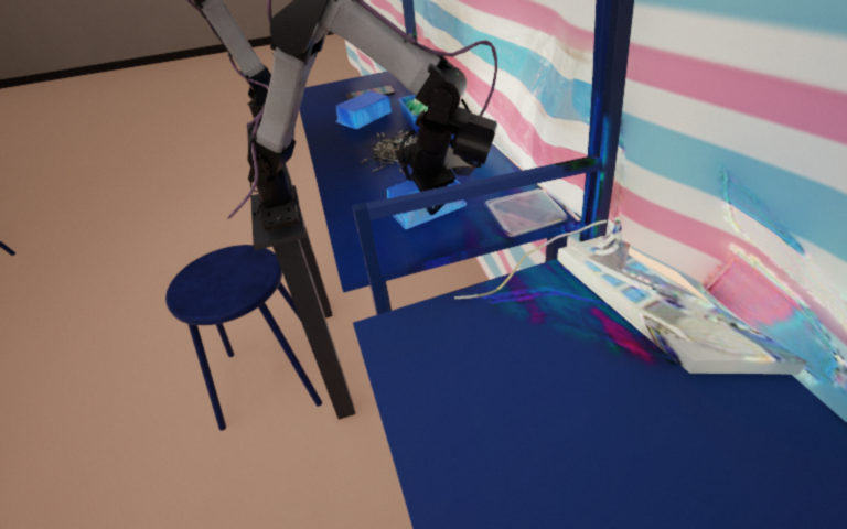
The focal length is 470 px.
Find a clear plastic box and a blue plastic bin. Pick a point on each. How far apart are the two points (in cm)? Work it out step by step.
Clear plastic box: at (525, 207), depth ≈ 95.5 cm
Blue plastic bin: at (368, 111), depth ≈ 135.9 cm
Offset across the image ≈ 48.6 cm
Depth offset = 135.9 - 95.5 = 40.4 cm
Straight-line distance = √(offset across the image² + depth offset²) = √(48.6² + 40.4²) = 63.2 cm
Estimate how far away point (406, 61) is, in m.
0.726
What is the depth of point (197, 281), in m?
1.334
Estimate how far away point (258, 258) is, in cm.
139.0
